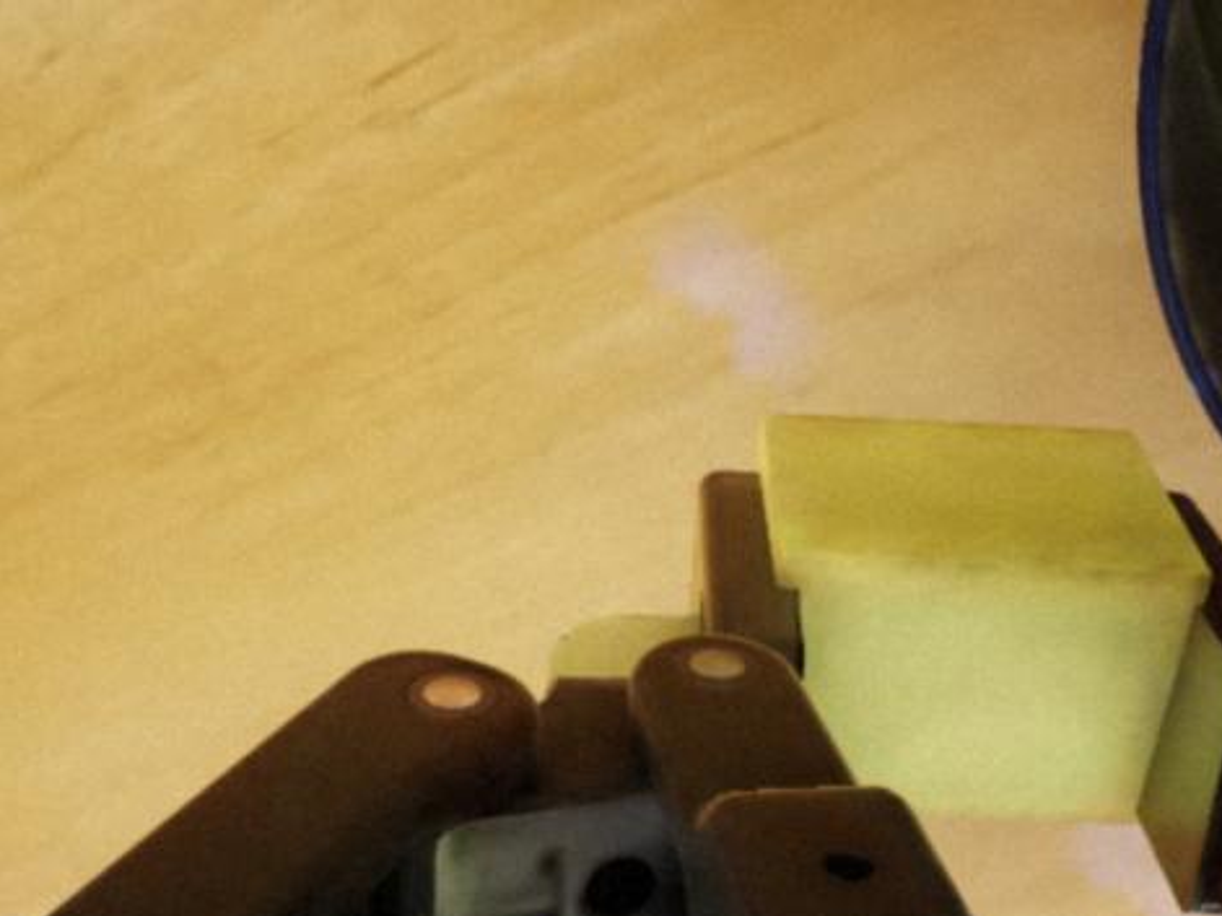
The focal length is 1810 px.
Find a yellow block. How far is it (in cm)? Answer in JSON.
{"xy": [1039, 611], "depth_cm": 14.3}
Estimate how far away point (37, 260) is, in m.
0.265
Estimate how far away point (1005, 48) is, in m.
0.238
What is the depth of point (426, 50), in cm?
24.2
